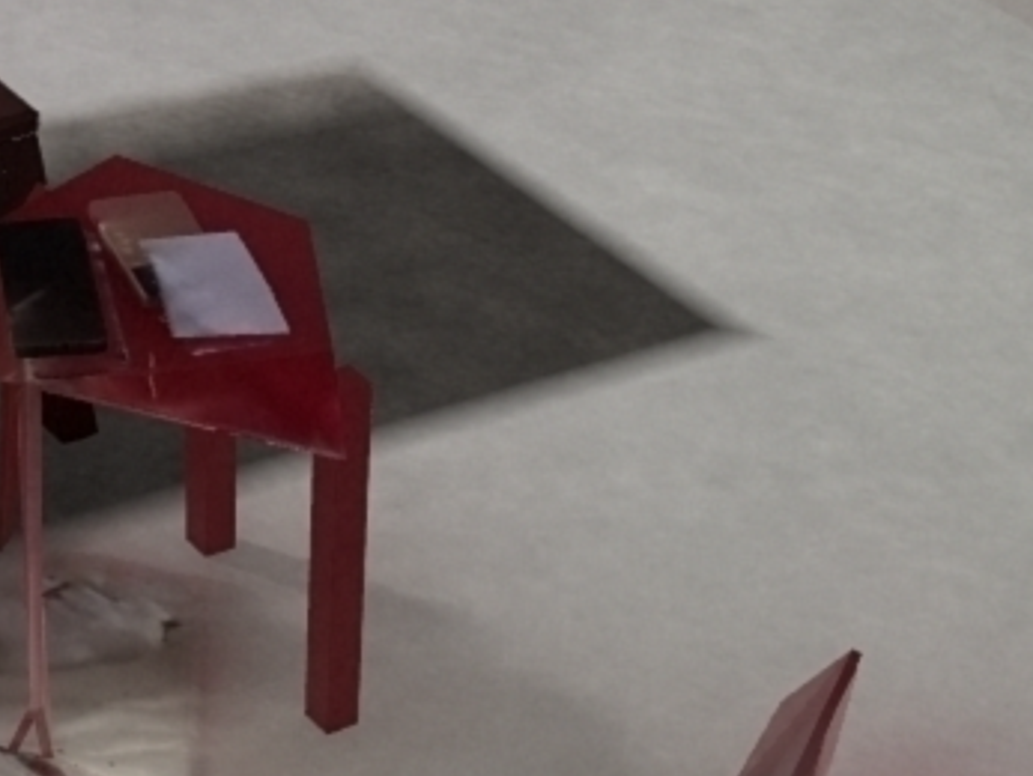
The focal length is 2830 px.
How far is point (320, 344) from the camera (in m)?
1.972
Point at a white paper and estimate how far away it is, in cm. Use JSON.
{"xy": [186, 276], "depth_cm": 200.9}
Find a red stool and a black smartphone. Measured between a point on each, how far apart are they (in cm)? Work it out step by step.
Red stool: at (255, 395), depth ≈ 193.9 cm
Black smartphone: at (31, 264), depth ≈ 200.4 cm
Gap in the image plane ≈ 19.1 cm
Depth gap = 200.4 - 193.9 = 6.5 cm
Total distance = √(gap in the image plane² + depth gap²) = √(19.1² + 6.5²) = 20.2 cm
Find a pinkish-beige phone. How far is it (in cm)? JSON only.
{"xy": [168, 210], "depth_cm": 208.1}
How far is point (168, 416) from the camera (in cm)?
191.9
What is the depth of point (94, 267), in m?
2.028
